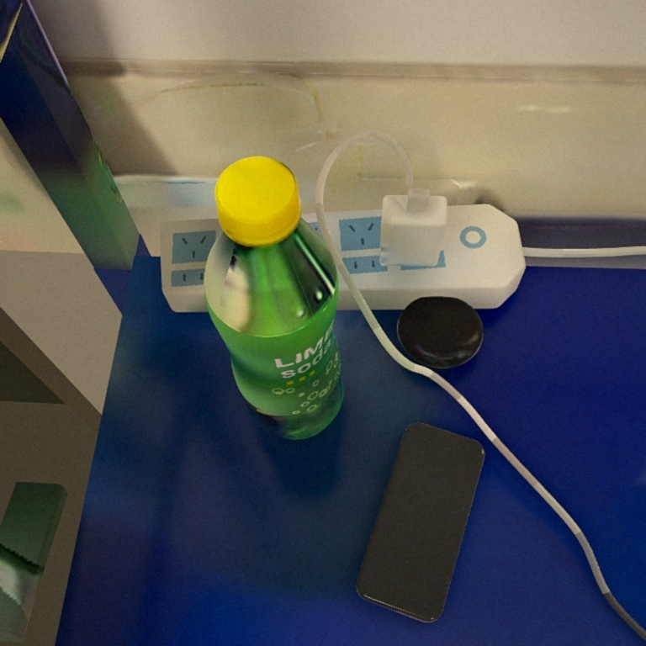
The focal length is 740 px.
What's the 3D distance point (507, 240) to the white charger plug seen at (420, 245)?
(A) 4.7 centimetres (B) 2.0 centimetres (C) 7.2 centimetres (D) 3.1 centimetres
C
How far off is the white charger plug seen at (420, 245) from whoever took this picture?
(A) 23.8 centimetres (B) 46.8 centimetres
B
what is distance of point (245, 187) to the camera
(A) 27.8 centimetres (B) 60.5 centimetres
A
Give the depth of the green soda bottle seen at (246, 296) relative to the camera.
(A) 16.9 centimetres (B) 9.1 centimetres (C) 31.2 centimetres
C
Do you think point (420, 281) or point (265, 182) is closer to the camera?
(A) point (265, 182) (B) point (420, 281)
A
